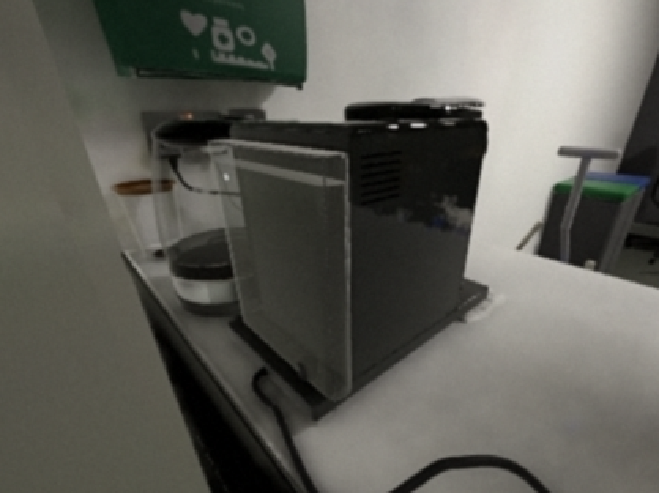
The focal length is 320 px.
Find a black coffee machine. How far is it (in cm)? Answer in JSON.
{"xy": [388, 197], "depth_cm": 25.1}
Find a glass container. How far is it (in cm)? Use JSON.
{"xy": [201, 309], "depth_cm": 43.1}
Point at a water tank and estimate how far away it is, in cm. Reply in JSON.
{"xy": [287, 274], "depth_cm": 26.2}
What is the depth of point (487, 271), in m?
0.558
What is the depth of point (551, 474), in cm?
24.6
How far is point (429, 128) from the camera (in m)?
0.256
